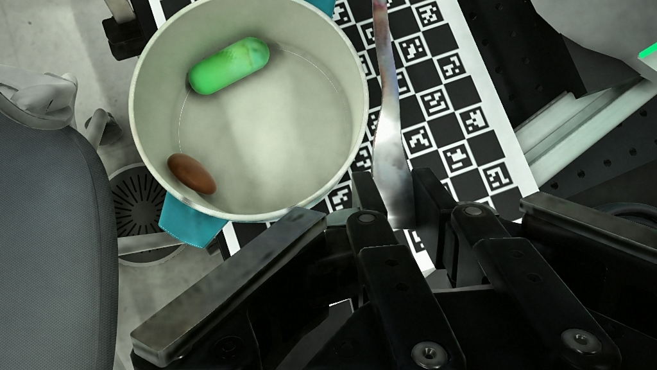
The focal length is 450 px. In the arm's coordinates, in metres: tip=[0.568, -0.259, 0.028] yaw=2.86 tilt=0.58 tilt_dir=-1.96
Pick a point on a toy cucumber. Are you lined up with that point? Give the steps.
Toy cucumber: pixel (213, 78)
Spot straight below the gripper: (349, 222)
Error right in the picture ~ -0.081 m
Error up in the picture ~ 0.092 m
Picture right, in the arm's axes = (cos(yaw), sin(yaw)) = (cos(2.86), sin(2.86)) = (-0.961, 0.278)
Picture up, in the arm's axes = (-sin(yaw), cos(yaw)) = (-0.278, -0.961)
Move = error right * picture right + error up * picture up = -0.081 * (-0.961, 0.278) + 0.092 * (-0.278, -0.961) = (0.052, -0.111) m
Goal = tip + move = (0.568, -0.259) + (0.052, -0.111) = (0.620, -0.370) m
Length of the move = sqrt(0.052**2 + (-0.111)**2) = 0.123 m
Lined up (within 0.02 m)? 0.123 >= 0.02, so no
